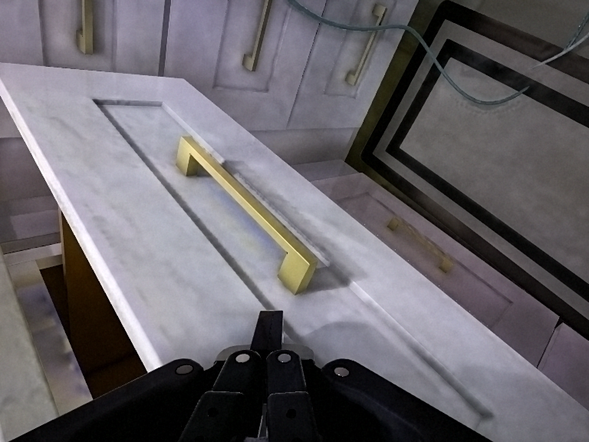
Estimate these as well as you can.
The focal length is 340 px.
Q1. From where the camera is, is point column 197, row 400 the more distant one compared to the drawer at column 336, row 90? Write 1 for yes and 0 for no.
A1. 0

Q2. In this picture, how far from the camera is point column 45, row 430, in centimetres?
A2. 8.4 cm.

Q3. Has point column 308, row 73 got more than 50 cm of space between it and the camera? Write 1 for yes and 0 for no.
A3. 1

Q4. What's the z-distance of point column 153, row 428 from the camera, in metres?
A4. 0.108 m.

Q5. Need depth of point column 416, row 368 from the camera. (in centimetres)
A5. 18.9 cm.

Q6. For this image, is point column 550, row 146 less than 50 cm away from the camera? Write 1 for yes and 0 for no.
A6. 0

